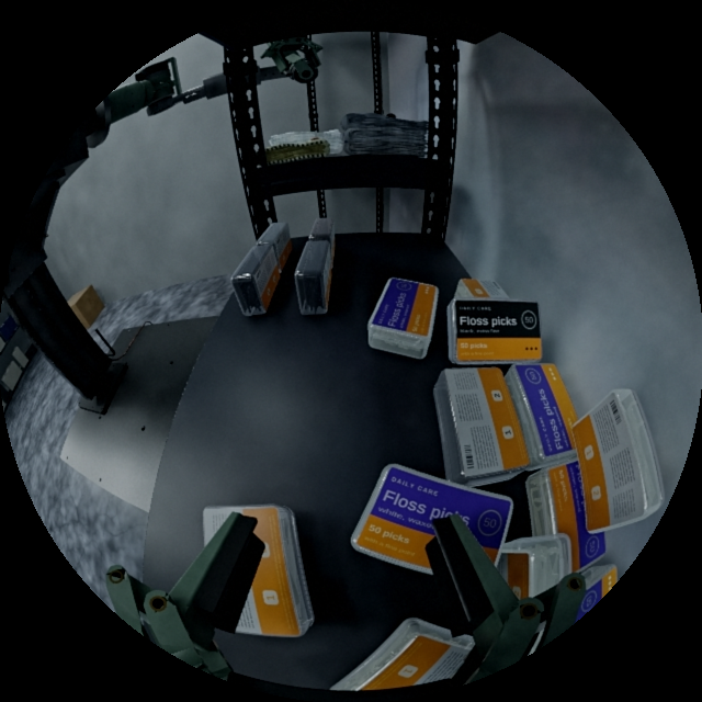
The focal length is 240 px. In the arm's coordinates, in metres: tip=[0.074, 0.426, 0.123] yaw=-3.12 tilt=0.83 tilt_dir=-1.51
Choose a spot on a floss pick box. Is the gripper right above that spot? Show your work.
Floss pick box: at (402, 306)
Going straight down, the gripper lands at: (350, 523)
Gap right in the picture ~ 0.051 m
Gap up in the picture ~ 0.178 m
Picture right, in the arm's axes = (cos(yaw), sin(yaw)) = (cos(-3.12), sin(-3.12)) = (-1.000, -0.022)
Picture up, in the arm's axes = (-sin(yaw), cos(yaw)) = (0.022, -1.000)
Move = gap right * picture right + gap up * picture up = 0.051 * (-1.000, -0.022) + 0.178 * (0.022, -1.000) = (-0.047, -0.179) m
Goal = tip + move = (0.074, 0.426) + (-0.047, -0.179) = (0.027, 0.247) m
Distance to move = sqrt((-0.047)**2 + (-0.179)**2) = 0.185 m
Lined up (within 0.02 m)? 0.185 >= 0.02, so no
